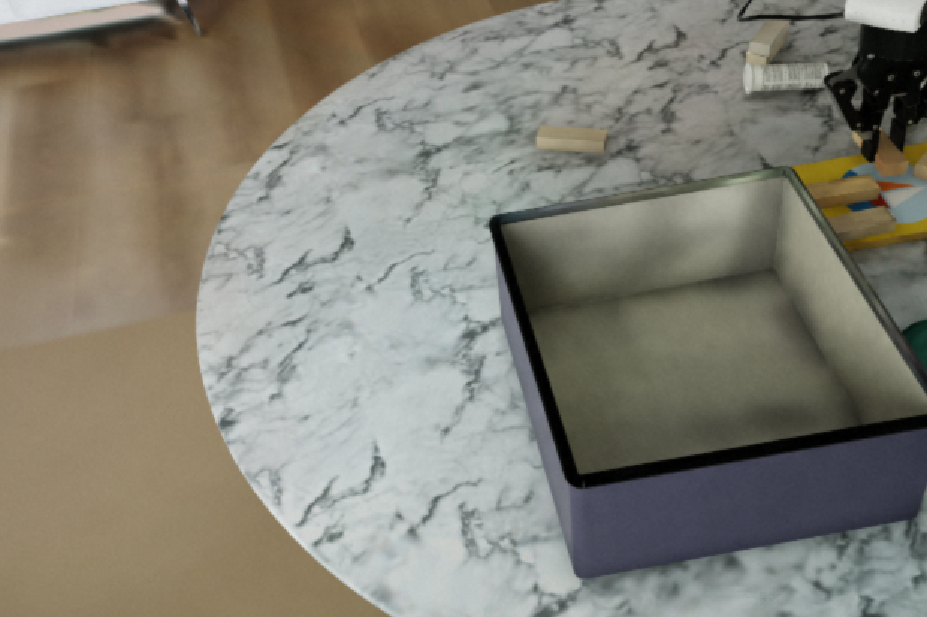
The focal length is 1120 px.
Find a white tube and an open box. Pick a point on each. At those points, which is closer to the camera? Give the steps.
White tube: at (805, 78), depth ≈ 126.1 cm
Open box: at (734, 312), depth ≈ 100.4 cm
Comparison: 100.4 < 126.1
Closer: open box
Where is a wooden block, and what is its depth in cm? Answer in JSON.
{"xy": [896, 165], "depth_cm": 110.6}
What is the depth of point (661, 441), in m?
0.897
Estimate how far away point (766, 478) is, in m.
0.763
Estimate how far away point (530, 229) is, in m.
0.960
